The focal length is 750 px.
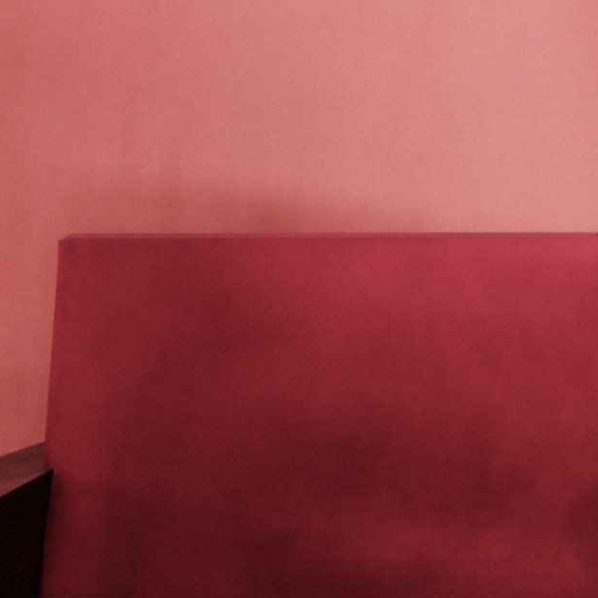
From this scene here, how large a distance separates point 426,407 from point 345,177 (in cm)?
11.6

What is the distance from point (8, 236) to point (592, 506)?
0.15 meters

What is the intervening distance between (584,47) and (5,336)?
0.16m

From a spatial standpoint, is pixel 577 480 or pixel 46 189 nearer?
pixel 577 480

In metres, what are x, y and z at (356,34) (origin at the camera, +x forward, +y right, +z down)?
(0.188, 0.015, -0.067)

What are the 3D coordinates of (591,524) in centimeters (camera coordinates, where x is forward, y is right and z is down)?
(7.0, 2.7, 2.1)

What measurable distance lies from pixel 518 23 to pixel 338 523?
0.521ft

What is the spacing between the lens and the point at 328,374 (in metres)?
0.07

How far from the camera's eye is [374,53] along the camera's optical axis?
0.19 meters

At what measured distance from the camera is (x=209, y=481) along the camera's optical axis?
0.232 feet

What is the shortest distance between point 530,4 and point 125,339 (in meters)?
0.16

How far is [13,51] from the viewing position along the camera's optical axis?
185 mm

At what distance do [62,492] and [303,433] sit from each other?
0.02 m

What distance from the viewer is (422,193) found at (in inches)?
7.10

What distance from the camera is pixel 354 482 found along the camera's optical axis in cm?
7.1

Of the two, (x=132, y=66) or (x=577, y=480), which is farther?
(x=132, y=66)

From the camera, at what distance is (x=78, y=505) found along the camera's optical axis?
0.231 feet

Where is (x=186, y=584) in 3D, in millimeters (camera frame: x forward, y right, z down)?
(69, -10, 26)

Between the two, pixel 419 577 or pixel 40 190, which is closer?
pixel 419 577

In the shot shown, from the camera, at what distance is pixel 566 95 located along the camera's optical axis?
0.18 m

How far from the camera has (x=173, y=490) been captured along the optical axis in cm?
7.1
